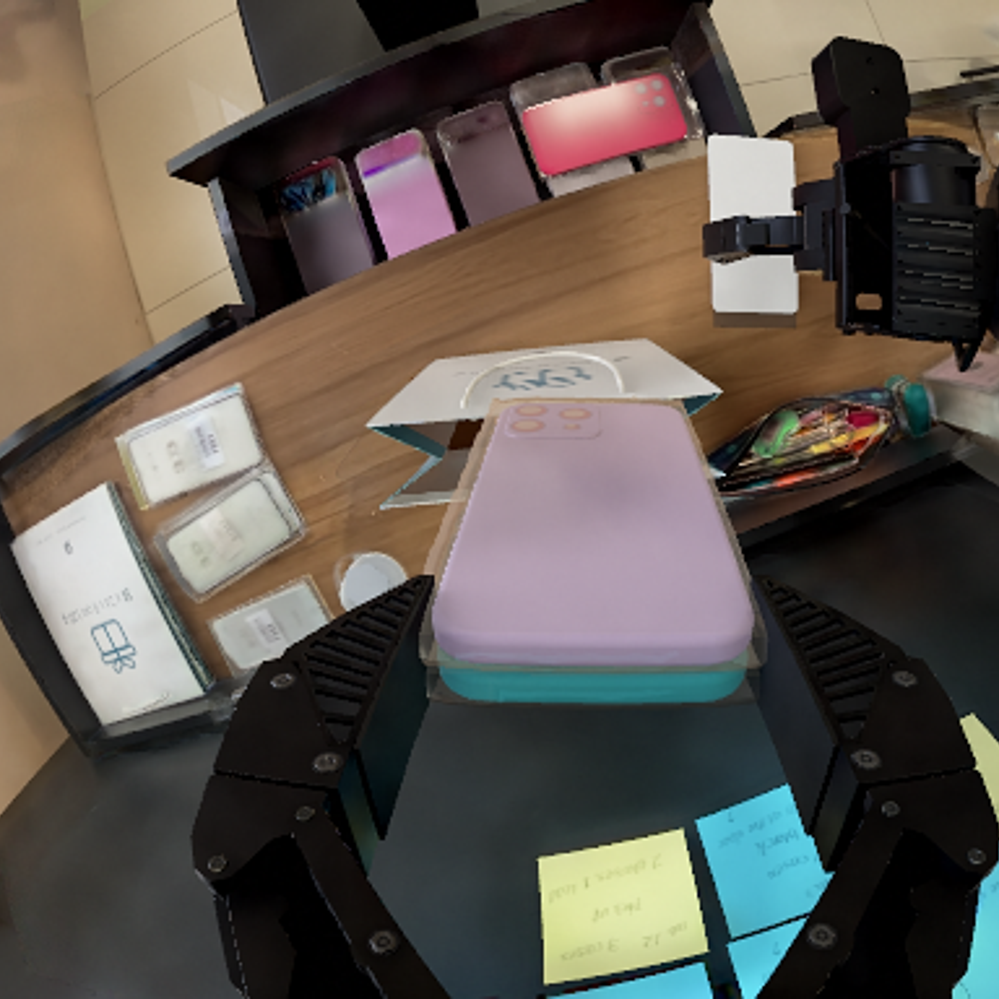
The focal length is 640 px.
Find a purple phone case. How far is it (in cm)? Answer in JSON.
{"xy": [625, 584], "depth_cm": 16.0}
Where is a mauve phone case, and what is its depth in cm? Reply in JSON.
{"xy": [482, 193], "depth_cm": 61.0}
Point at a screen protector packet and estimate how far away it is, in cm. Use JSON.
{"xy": [225, 542], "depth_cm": 55.8}
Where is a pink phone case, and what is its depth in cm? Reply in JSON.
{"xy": [565, 115], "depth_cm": 58.1}
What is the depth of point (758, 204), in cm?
51.2
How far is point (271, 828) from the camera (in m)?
0.079
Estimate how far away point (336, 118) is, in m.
0.518
